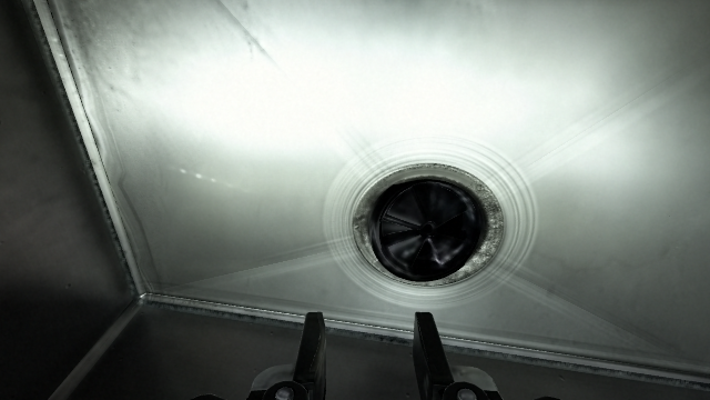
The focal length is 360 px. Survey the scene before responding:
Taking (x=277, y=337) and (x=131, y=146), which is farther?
(x=277, y=337)

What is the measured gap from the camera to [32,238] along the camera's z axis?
0.781 ft

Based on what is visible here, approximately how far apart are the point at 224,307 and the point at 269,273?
0.205 ft

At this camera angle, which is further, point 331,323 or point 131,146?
point 331,323

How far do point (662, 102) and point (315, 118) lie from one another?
207 millimetres

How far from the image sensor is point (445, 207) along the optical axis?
274mm

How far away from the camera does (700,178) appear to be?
0.227m

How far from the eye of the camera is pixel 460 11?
7.85 inches

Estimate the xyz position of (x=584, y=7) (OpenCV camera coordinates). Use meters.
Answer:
(0.121, -0.101, 0.191)

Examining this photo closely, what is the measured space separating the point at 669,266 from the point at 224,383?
344 mm

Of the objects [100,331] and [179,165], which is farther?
[100,331]

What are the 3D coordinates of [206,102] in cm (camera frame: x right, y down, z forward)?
(-10.0, -6.6, 24.5)

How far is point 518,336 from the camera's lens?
0.312 metres

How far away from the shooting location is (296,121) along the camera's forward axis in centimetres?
24.6

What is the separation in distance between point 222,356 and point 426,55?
0.281m

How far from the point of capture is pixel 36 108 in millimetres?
230

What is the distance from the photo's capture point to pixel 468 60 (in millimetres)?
212
